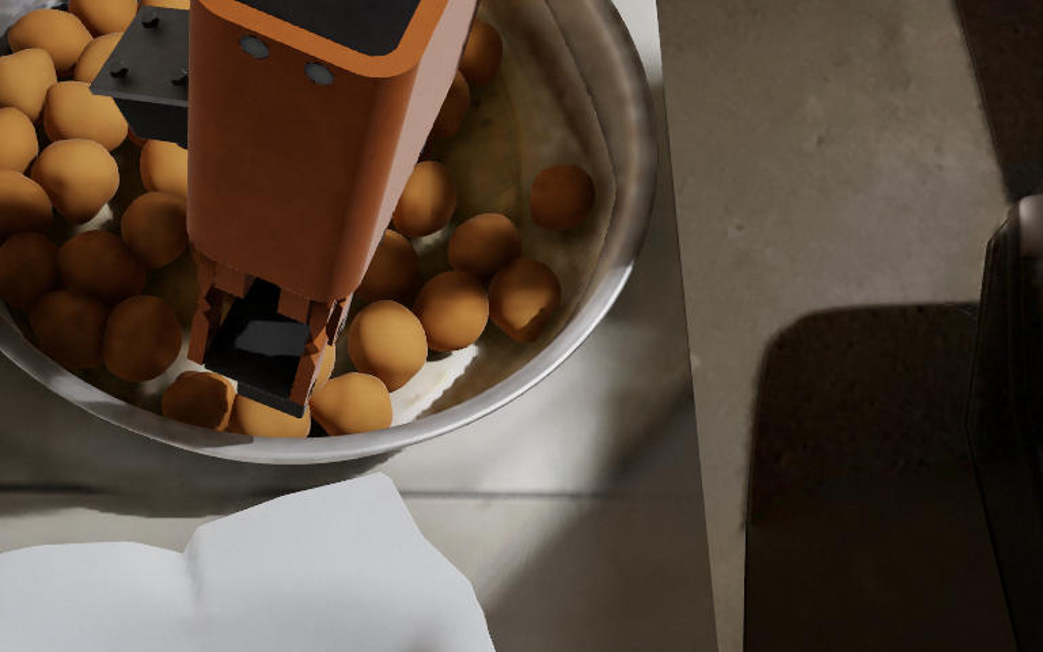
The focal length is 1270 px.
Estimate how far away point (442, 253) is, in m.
0.51
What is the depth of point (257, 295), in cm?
32.4
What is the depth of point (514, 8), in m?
0.55
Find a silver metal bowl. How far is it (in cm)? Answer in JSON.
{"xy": [636, 188], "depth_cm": 47.5}
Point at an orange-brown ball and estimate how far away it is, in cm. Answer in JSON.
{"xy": [61, 314], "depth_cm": 44.0}
